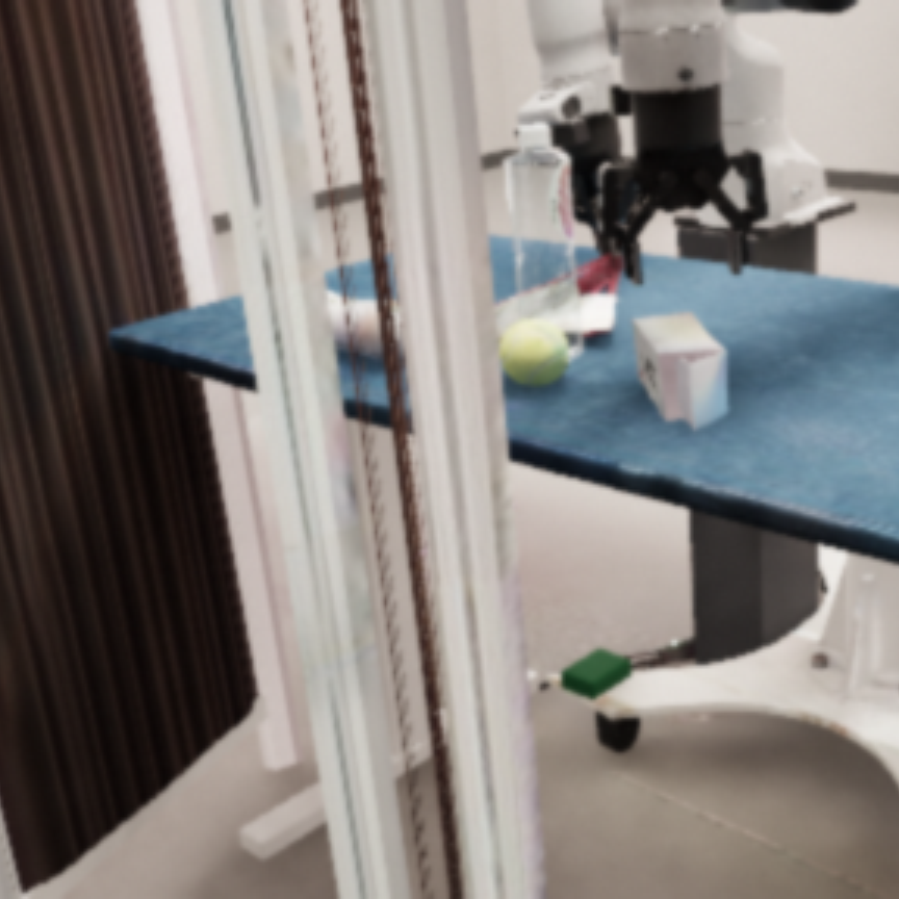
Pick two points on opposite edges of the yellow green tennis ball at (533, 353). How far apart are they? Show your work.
Actual size: about 6.3 cm
Edge pixels: (533, 318), (533, 386)
Size in pixels = 386 - 318 = 68 px
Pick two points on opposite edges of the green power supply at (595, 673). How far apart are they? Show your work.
Actual size: about 9.3 cm
Edge pixels: (571, 690), (623, 655)
Size in pixels = sqrt((623 - 571)^2 + (690 - 655)^2) = 63 px
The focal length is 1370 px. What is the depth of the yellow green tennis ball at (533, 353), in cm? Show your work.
Distance = focal length * actual size / size in pixels = 1370 * 6.3 / 68 = 126.9 cm
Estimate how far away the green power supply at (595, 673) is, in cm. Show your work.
Distance = focal length * actual size / size in pixels = 1370 * 9.3 / 63 = 202.2 cm
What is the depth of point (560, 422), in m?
1.200
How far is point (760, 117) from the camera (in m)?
1.835
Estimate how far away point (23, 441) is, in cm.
151.1
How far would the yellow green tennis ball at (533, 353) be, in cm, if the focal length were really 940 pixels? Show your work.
Distance = focal length * actual size / size in pixels = 940 * 6.3 / 68 = 87.1 cm
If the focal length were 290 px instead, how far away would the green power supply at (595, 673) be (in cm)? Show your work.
Distance = focal length * actual size / size in pixels = 290 * 9.3 / 63 = 42.8 cm
